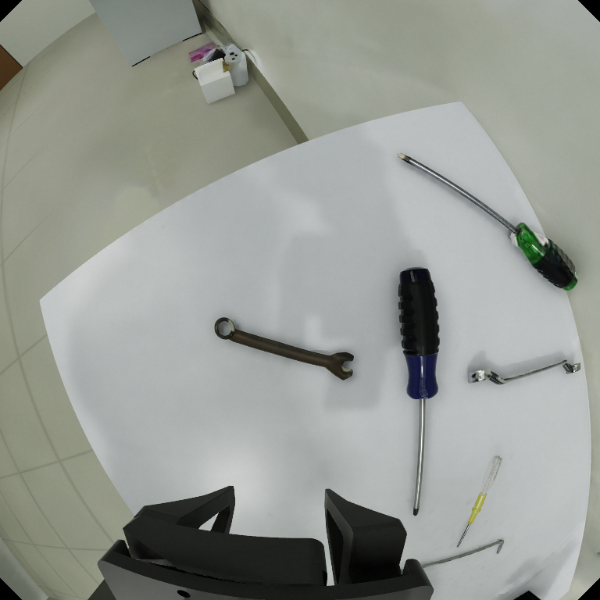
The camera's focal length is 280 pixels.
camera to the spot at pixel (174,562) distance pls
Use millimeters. 55
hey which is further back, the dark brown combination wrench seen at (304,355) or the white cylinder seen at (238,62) white cylinder
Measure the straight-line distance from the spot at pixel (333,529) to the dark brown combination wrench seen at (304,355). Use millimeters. 144
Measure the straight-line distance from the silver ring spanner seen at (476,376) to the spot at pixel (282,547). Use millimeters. 233
